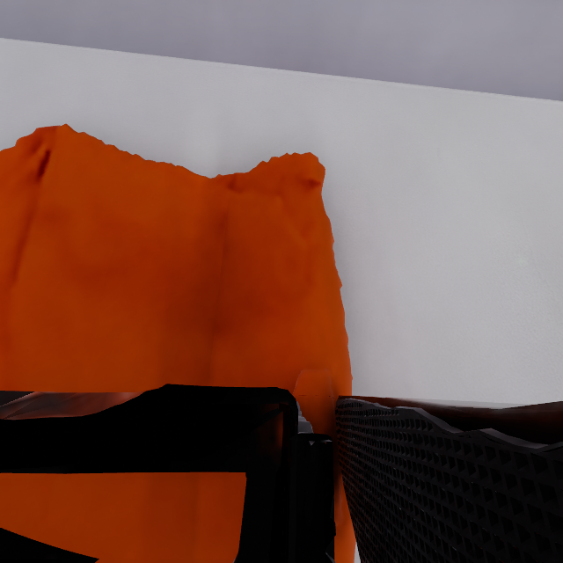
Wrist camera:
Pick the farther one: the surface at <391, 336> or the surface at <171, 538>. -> surface at <391, 336>
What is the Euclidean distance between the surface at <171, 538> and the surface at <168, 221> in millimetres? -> 112
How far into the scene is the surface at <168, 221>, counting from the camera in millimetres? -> 134
